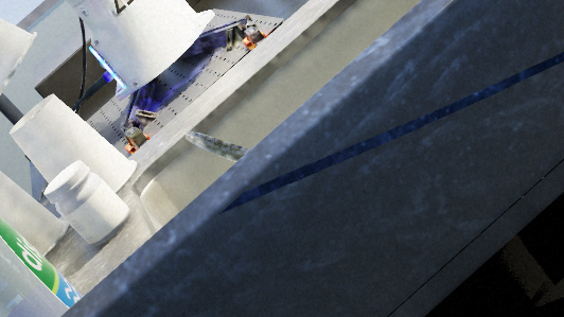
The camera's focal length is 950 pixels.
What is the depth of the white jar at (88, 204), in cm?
83.9
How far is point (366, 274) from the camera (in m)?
0.44
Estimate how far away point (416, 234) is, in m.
0.45
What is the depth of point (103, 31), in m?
1.32
